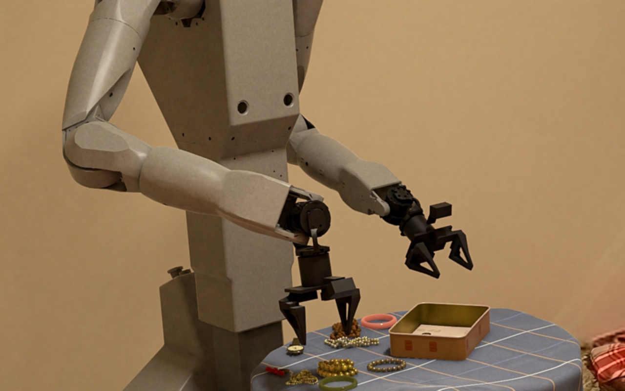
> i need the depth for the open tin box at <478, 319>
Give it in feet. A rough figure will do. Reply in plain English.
Looks like 9 ft.
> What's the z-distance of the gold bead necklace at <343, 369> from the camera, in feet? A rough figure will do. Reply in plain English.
I'd say 8 ft.
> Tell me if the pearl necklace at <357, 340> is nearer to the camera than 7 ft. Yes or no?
No
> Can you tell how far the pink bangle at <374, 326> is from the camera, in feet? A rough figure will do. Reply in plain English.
Maybe 9 ft.
